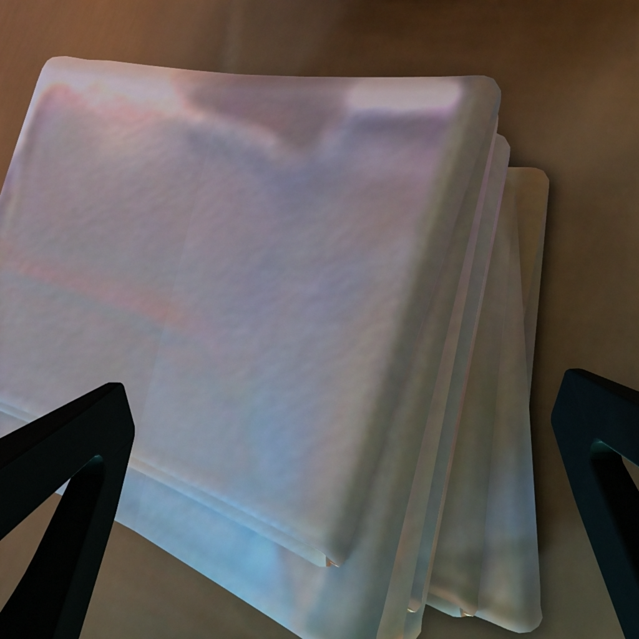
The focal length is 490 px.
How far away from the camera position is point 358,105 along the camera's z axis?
14.8 centimetres

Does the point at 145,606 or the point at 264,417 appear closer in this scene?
the point at 264,417

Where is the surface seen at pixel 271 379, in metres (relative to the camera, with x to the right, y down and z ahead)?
(-0.014, 0.017, 0.140)

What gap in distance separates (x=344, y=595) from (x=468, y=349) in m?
0.07

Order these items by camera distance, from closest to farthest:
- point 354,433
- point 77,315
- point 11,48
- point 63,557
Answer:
1. point 63,557
2. point 354,433
3. point 77,315
4. point 11,48

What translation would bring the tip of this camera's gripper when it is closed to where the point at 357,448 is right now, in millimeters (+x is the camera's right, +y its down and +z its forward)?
(5, 16, 22)

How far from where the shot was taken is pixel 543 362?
0.17 m

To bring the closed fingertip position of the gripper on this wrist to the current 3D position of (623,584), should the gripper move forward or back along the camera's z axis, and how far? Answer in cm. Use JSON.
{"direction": "back", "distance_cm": 2.1}

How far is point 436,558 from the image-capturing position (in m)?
0.14

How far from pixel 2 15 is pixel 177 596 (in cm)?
40.7

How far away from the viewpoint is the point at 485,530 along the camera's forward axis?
0.14m

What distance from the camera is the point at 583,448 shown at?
0.299 ft

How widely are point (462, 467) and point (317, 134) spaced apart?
4.32 inches

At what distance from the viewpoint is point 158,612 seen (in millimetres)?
213

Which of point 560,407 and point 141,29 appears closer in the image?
point 560,407

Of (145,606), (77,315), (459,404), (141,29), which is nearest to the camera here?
(459,404)

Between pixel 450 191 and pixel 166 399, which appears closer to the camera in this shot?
pixel 450 191

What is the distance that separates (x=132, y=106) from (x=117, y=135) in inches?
0.44

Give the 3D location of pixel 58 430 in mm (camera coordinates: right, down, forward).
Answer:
(-40, 17, 75)

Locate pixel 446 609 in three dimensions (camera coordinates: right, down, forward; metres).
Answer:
(0.037, 0.085, 0.143)

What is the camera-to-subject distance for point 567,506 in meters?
0.15

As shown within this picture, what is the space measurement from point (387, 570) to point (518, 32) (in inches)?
7.64

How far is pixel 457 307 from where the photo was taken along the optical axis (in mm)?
142

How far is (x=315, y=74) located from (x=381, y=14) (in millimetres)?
38

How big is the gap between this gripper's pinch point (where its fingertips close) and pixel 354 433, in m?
0.03

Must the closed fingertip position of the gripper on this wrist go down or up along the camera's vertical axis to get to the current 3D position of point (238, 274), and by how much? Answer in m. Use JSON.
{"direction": "up", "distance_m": 0.030}

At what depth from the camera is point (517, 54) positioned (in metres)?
0.19
